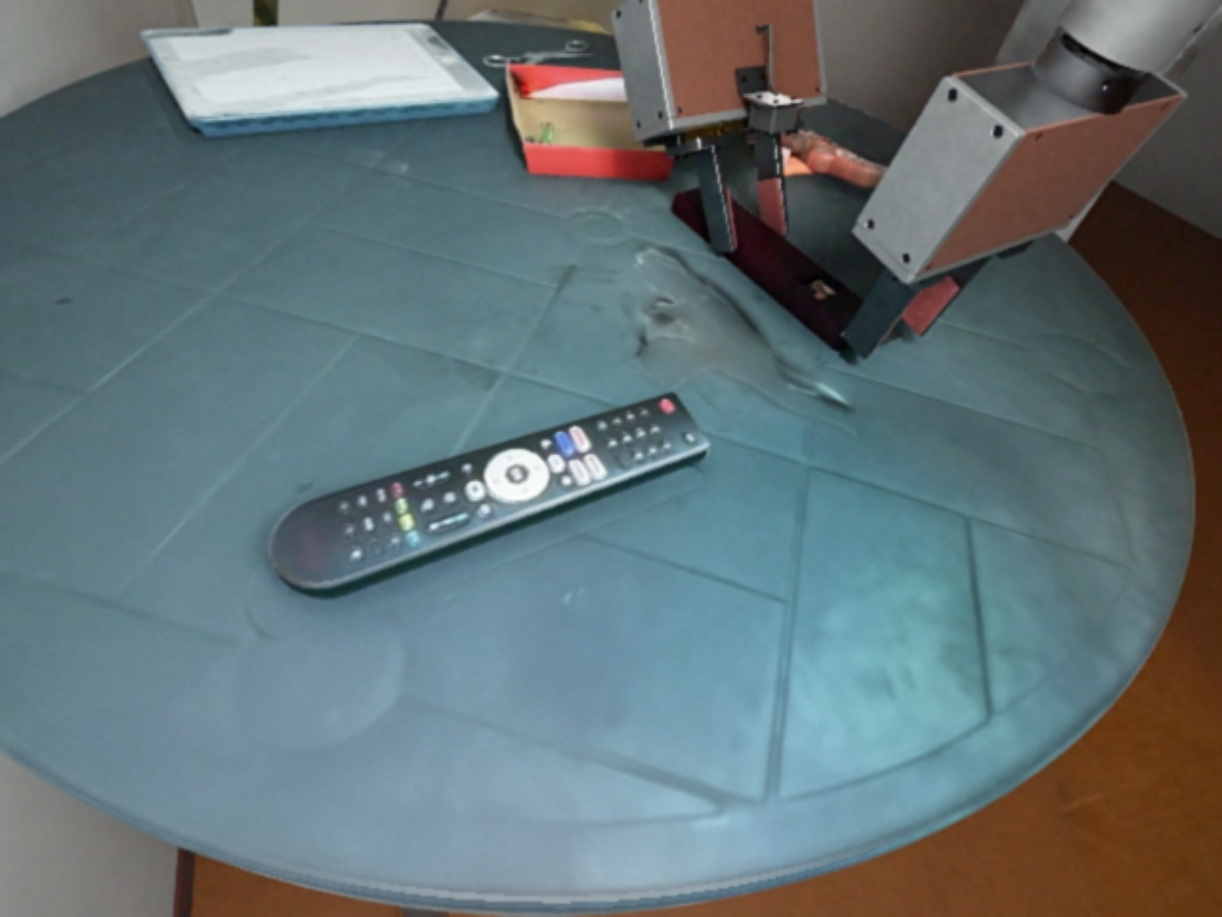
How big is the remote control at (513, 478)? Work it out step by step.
Actual size ≈ 21.8 cm
Opposite edges: (274, 567), (689, 413)
Size in the image = √((689 - 274)² + (567 - 413)²) = 443 px
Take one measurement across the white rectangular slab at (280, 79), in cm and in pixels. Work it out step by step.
Actual size ≈ 26.2 cm
Opposite edges: (166, 83), (479, 74)
Size in the image = √((479 - 166)² + (83 - 74)²) = 313 px
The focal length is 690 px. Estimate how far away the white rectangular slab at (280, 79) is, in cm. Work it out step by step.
Depth = focal length · actual size / size in the image = 690 · 26.2 / 313 = 57.8 cm
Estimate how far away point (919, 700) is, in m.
0.310
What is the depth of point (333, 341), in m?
0.415
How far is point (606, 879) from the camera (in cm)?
24.8
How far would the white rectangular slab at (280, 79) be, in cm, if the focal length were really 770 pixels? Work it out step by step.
Depth = focal length · actual size / size in the image = 770 · 26.2 / 313 = 64.5 cm
